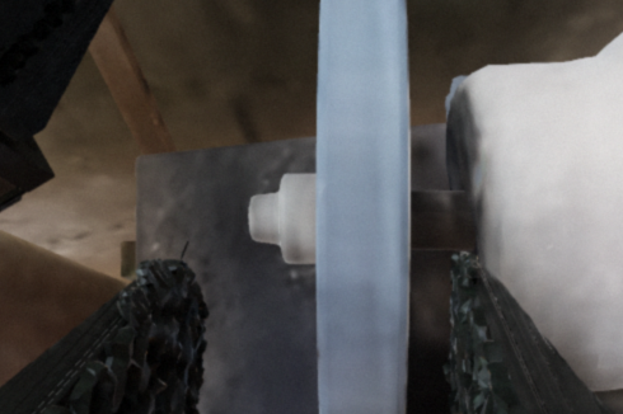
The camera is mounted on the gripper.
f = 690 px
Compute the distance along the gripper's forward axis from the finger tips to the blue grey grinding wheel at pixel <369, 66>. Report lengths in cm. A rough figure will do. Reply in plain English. That'd be 3 cm.
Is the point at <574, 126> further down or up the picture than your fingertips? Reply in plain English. In the picture, the point at <574, 126> appears further up.
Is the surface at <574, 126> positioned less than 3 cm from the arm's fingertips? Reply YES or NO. NO
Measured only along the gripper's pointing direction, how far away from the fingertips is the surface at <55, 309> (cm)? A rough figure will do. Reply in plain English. Roughly 16 cm ahead of the tips.
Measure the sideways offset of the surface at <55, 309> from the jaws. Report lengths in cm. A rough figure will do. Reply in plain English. For the surface at <55, 309>: 15 cm left.
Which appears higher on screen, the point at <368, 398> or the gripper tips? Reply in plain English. In the photo, the gripper tips appear higher than the point at <368, 398>.
